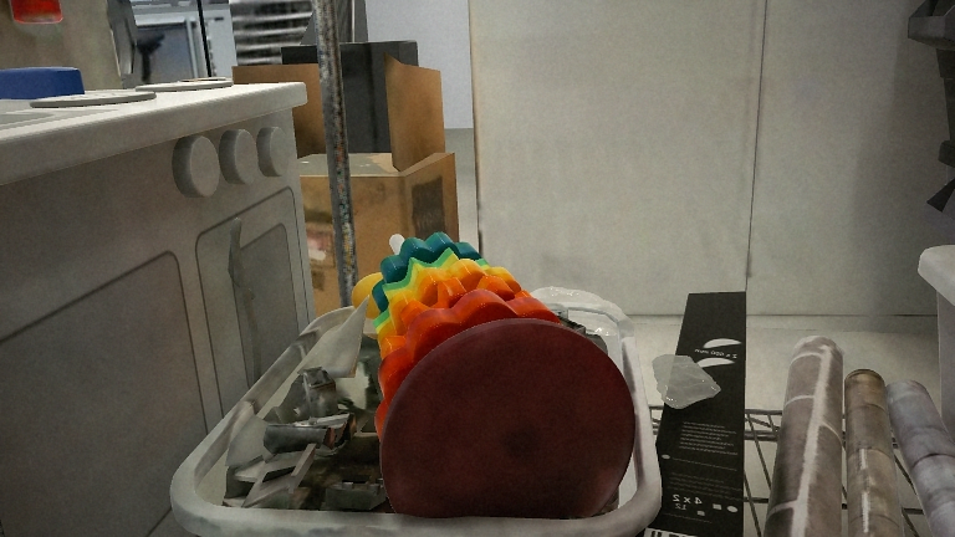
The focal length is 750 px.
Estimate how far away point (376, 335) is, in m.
0.736
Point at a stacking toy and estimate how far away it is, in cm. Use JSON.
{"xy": [450, 426], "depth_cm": 40.2}
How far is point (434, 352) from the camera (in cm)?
41.0
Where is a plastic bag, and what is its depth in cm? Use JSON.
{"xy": [688, 383], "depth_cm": 53.7}
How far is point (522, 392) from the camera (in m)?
0.405
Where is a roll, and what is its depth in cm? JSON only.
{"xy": [817, 358], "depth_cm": 75.6}
